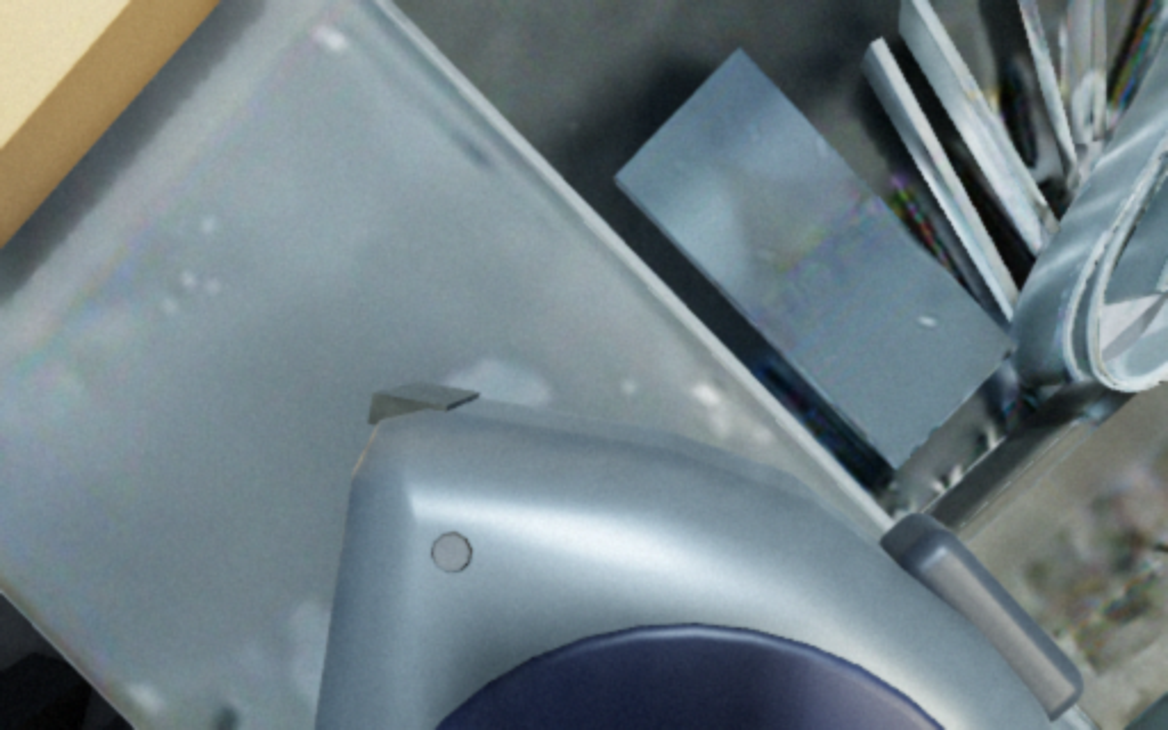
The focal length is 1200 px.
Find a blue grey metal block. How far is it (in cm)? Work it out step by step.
Pixel: (897, 366)
Edges: (674, 112), (957, 406)
Span in pixels = √((957 - 674)² + (406 - 112)²) = 408 px
Real span ≈ 13.4 cm
Depth = focal length · real span / span in pixels = 1200 · 13.4 / 408 = 39.4 cm
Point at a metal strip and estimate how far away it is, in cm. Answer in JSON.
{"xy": [1066, 240], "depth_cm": 39.2}
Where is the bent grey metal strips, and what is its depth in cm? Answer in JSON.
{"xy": [970, 229], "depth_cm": 41.1}
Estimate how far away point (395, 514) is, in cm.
8.7
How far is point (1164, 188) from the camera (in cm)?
36.9
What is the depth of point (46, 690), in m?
0.850
